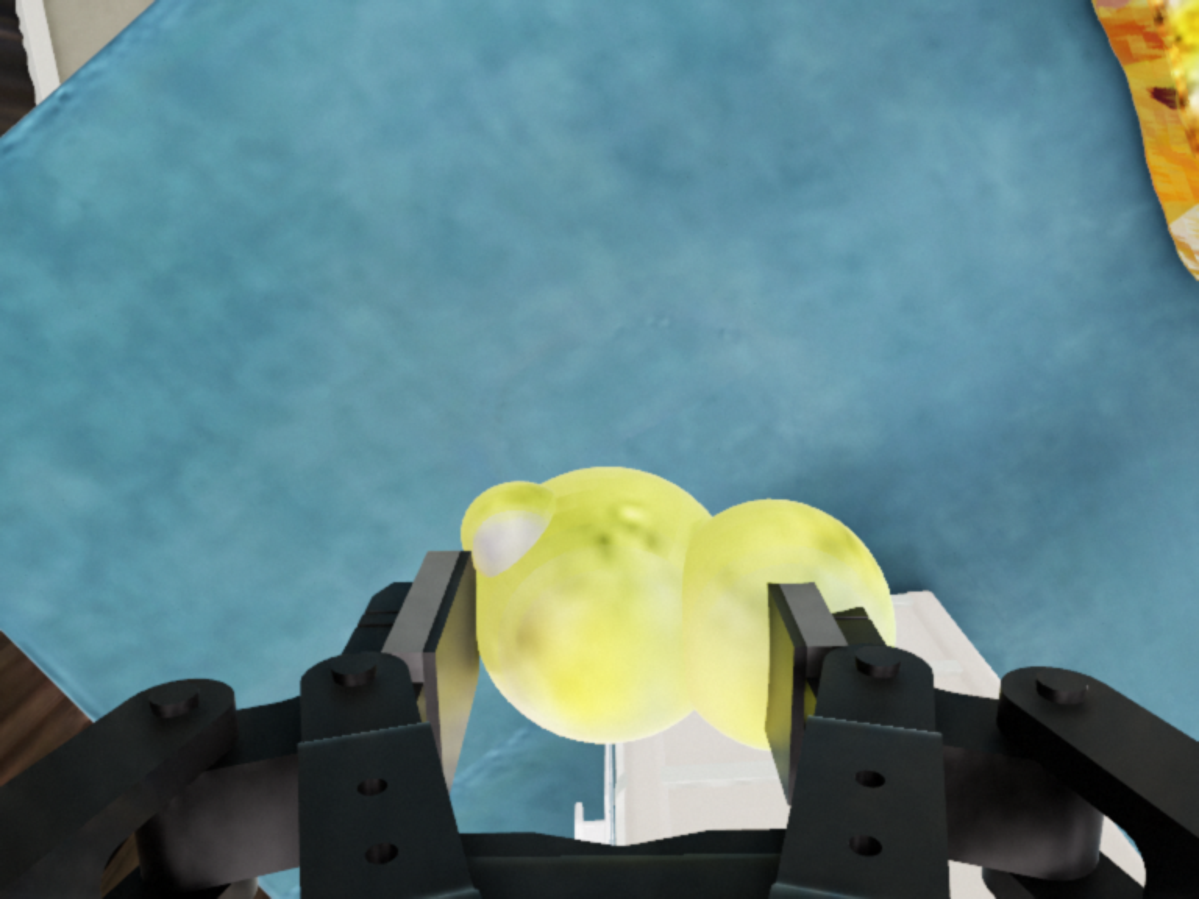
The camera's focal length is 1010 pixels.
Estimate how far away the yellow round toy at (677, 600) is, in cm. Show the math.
Physical size ≈ 3.6 cm
Opposite edges: (672, 725), (682, 490)
Apparent size = √((682 - 672)² + (725 - 490)²) = 235 px
Depth = focal length × physical size / apparent size = 1010 × 3.6 / 235 = 15.5 cm
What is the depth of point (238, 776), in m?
0.107
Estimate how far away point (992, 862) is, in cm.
11.0
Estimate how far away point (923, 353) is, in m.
0.414
